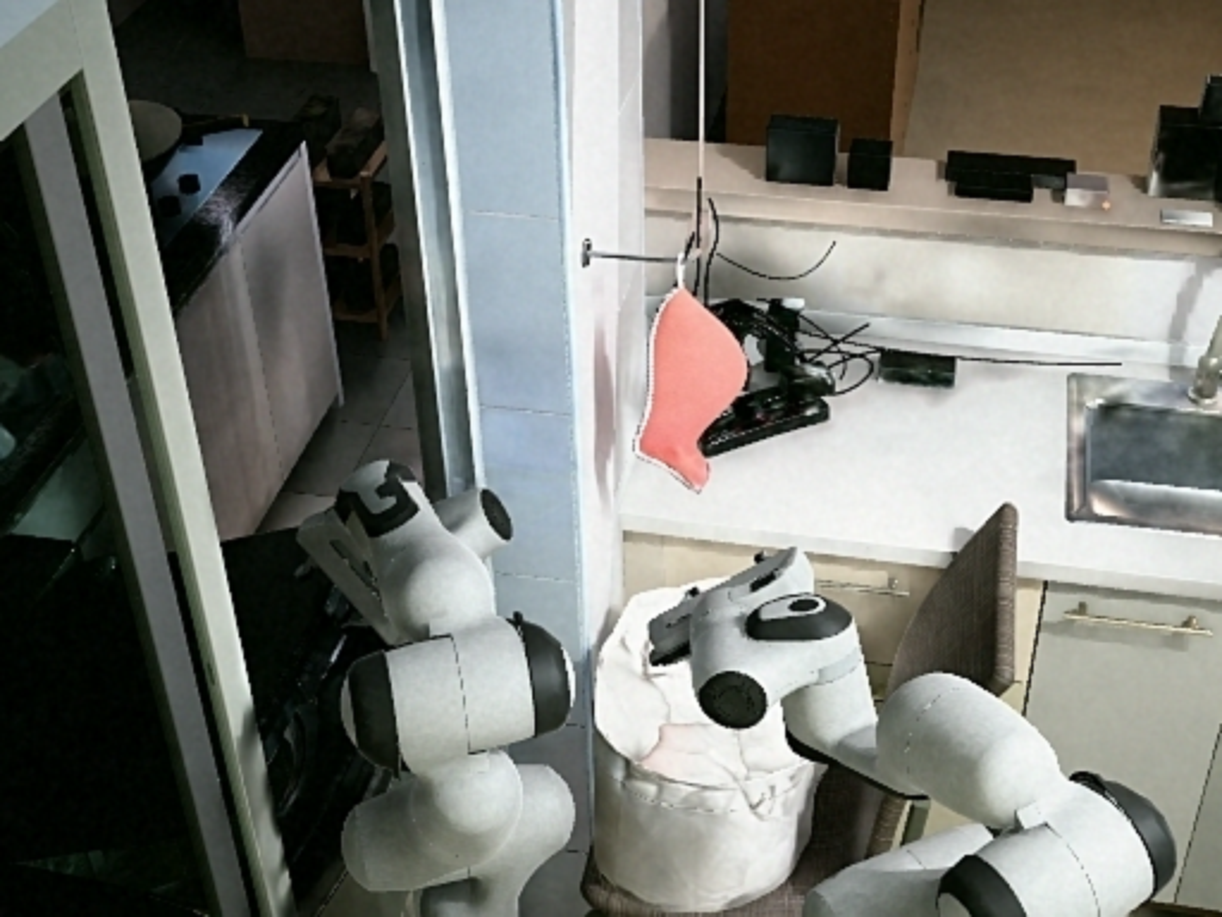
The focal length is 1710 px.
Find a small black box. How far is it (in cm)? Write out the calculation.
Position in the image: (872, 156)
Edge pixels: (869, 138), (869, 190)
Span in pixels = 190 - 138 = 52 px
Real span ≈ 8.8 cm
Depth = focal length · real span / span in pixels = 1710 · 8.8 / 52 = 289.4 cm
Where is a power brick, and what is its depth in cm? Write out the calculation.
Position in the image: (927, 371)
Edge pixels: (878, 366), (956, 373)
Span in pixels = √((956 - 878)² + (373 - 366)²) = 78 px
Real span ≈ 13.1 cm
Depth = focal length · real span / span in pixels = 1710 · 13.1 / 78 = 287.2 cm
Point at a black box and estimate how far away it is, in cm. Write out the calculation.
Position in the image: (786, 151)
Edge pixels: (766, 148), (837, 152)
Span in pixels = √((837 - 766)² + (152 - 148)²) = 71 px
Real span ≈ 12.1 cm
Depth = focal length · real span / span in pixels = 1710 · 12.1 / 71 = 291.4 cm
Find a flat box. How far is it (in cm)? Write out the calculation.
Position in the image: (967, 177)
Edge pixels: (957, 183), (1032, 189)
Span in pixels = √((1032 - 957)² + (189 - 183)²) = 75 px
Real span ≈ 12.5 cm
Depth = focal length · real span / span in pixels = 1710 · 12.5 / 75 = 285.0 cm
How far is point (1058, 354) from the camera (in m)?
3.002
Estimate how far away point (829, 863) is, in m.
2.665
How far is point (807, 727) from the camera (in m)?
1.787
